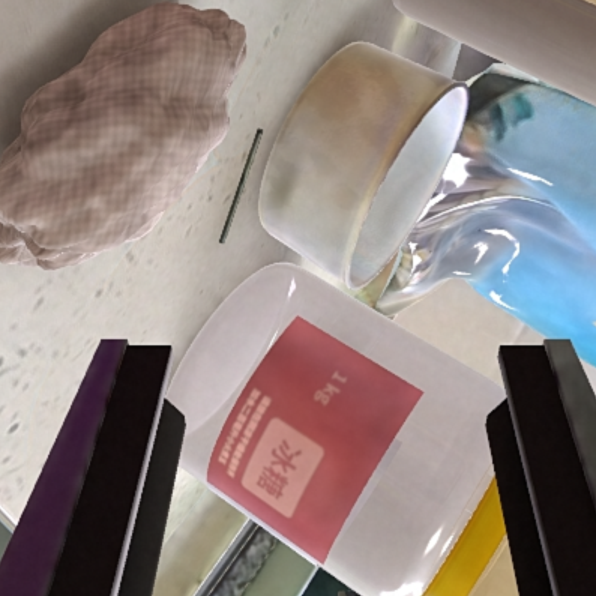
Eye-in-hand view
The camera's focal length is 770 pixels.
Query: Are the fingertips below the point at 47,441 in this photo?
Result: no
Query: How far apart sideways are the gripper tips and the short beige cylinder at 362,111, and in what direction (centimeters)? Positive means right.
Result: 1.2
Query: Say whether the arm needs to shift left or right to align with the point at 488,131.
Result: right
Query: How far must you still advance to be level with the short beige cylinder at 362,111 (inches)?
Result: 9.0
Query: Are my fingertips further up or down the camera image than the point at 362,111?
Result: down
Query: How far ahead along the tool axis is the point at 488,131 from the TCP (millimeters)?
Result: 305
